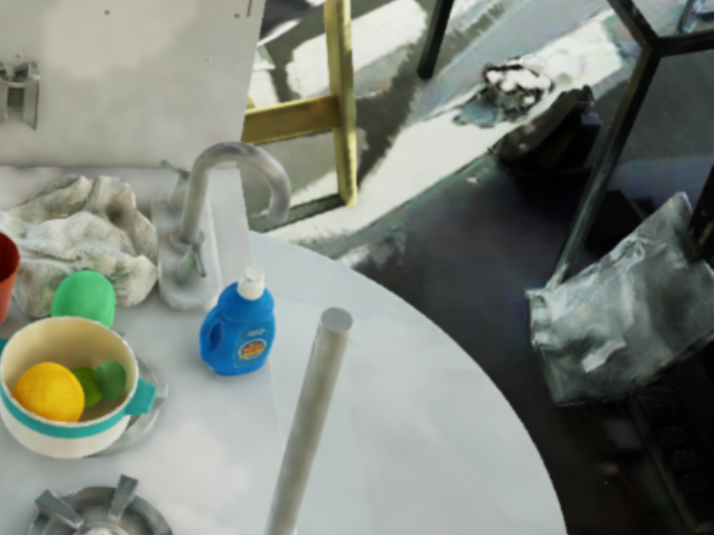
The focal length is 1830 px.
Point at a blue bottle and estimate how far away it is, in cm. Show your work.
Location: (231, 344)
Edge pixels: (203, 321), (274, 321)
Size in pixels = 274 - 203 = 71 px
Real size: about 6.7 cm
Distance from the camera = focal length * real size / size in pixels = 1830 * 6.7 / 71 = 172.7 cm
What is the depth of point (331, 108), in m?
3.527
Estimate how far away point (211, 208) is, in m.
1.902
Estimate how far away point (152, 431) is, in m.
1.700
